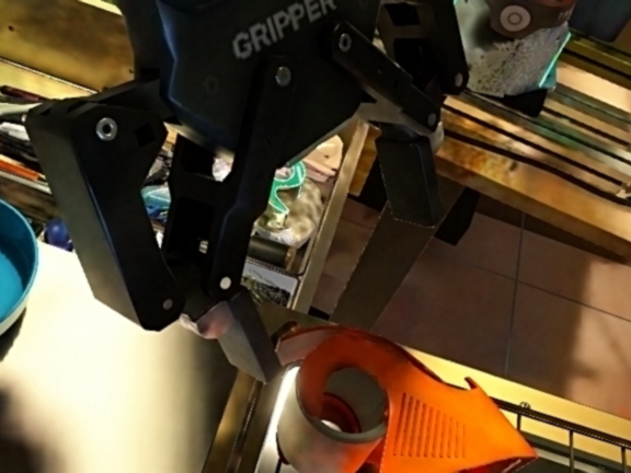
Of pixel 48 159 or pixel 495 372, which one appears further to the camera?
pixel 495 372

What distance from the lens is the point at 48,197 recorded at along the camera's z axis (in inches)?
26.33

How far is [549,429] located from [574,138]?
0.534 m

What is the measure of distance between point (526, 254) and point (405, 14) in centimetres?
163.5

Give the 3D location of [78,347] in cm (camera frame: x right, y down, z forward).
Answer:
(-16.0, 7.5, 41.9)

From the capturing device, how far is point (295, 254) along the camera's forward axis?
710mm

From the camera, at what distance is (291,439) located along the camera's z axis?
0.835 feet

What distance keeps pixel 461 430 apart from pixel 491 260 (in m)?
1.549

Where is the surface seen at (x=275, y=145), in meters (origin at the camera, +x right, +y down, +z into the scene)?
(-0.011, -0.025, 0.169)

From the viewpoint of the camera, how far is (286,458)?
270 millimetres

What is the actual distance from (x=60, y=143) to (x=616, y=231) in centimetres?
79.0

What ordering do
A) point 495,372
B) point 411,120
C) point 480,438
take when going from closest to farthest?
point 411,120 < point 480,438 < point 495,372

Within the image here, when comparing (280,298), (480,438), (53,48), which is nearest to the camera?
(480,438)

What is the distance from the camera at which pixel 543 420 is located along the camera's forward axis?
1.021 feet

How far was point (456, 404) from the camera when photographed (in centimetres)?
24.3

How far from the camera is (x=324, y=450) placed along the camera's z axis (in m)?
0.240

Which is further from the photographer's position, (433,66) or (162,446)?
(162,446)

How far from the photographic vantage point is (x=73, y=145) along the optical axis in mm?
134

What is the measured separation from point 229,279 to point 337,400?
0.137m

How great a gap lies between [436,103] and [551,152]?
65.4 centimetres

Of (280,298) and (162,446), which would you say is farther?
(280,298)

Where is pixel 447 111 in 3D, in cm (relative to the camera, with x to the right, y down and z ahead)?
(17.5, -16.6, 83.3)

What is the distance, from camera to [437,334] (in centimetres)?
156.3
